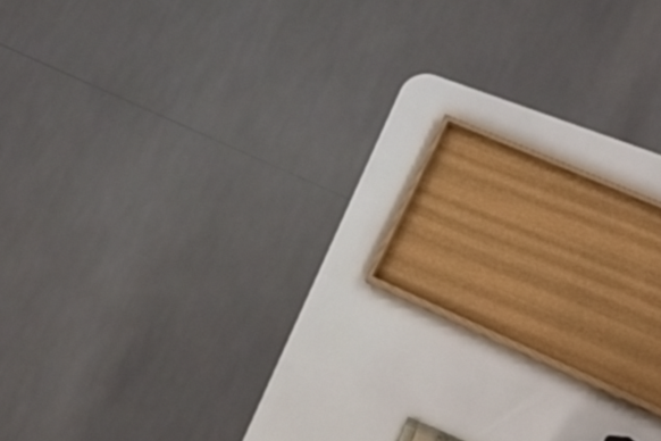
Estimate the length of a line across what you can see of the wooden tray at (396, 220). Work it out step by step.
Real span ≈ 25.8 cm
Opposite edges: (368, 279), (449, 114)
Span in the image = √((449 − 368)² + (279 − 114)²) = 184 px
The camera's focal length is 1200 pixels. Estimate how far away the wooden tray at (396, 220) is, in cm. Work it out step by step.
Depth = focal length × real span / span in the image = 1200 × 25.8 / 184 = 168.3 cm
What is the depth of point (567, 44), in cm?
254.0
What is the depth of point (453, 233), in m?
1.650
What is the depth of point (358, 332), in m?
1.641
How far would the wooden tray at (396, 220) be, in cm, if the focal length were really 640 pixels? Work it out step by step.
Depth = focal length × real span / span in the image = 640 × 25.8 / 184 = 89.7 cm
